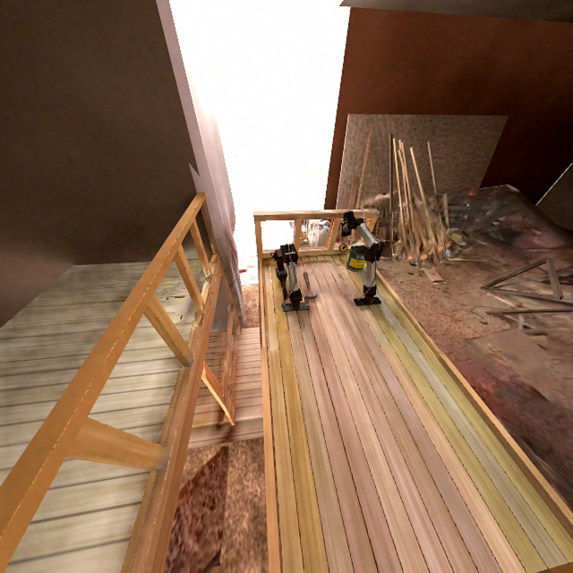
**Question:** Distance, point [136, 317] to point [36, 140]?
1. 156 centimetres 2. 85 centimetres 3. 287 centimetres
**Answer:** 1

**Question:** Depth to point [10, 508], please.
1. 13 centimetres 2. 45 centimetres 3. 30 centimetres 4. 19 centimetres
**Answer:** 3

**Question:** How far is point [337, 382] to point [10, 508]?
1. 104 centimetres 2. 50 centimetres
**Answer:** 1

